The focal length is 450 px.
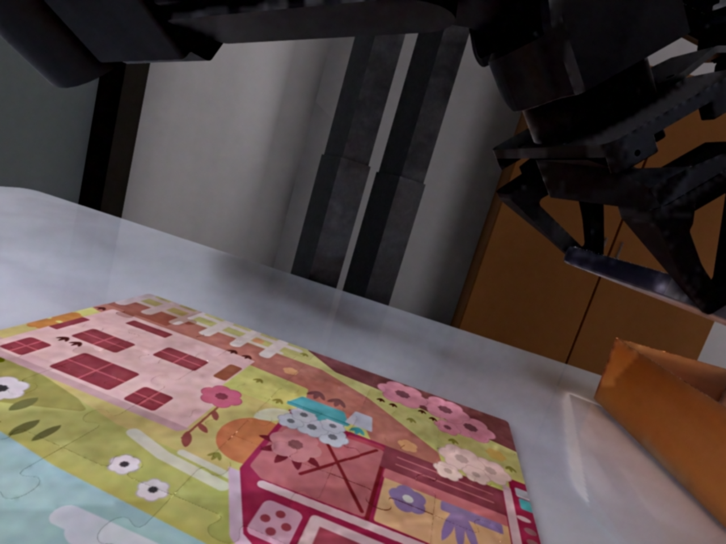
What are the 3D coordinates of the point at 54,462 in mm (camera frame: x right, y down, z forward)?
(-119, 74, 172)

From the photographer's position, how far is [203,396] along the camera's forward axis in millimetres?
247

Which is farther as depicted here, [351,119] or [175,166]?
[175,166]

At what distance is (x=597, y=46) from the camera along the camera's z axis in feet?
0.580

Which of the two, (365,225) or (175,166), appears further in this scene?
(175,166)

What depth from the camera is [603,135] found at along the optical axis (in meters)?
0.187

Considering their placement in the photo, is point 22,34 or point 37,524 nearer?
point 37,524

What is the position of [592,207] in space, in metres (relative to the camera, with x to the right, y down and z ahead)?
(0.147, -0.041, 0.285)

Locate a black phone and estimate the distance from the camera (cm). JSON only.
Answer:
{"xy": [592, 260], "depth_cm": 25.5}

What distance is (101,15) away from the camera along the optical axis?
0.806 feet

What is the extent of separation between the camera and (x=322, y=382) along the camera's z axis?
0.306m

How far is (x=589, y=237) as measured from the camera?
289mm

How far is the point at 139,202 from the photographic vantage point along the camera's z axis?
156.1cm

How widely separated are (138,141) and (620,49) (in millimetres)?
1574

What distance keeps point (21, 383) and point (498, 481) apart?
9.80 inches

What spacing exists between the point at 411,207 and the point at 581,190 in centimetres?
45.1

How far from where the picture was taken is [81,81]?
1.010 ft
